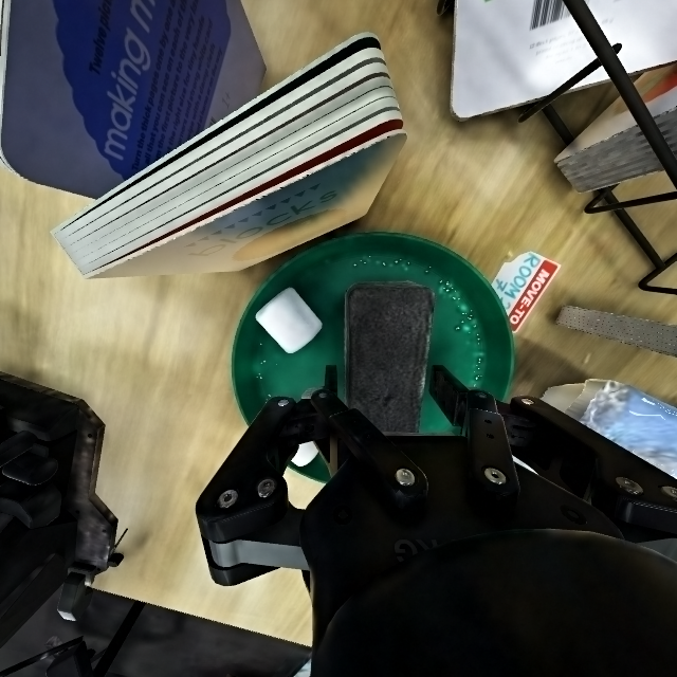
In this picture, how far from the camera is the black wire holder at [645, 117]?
The camera is 90 millimeters from the black wire holder at [645, 117].
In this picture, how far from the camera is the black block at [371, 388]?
The camera is 146 millimeters from the black block at [371, 388].
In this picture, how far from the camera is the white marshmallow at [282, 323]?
The camera is 135 millimeters from the white marshmallow at [282, 323].
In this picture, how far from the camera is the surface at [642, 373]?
The camera is 181 millimeters from the surface at [642, 373].
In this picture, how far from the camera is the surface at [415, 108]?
The camera is 132 millimeters from the surface at [415, 108].
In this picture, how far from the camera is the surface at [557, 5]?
The camera is 98 millimeters from the surface at [557, 5].
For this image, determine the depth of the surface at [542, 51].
Roughly 105 millimeters.
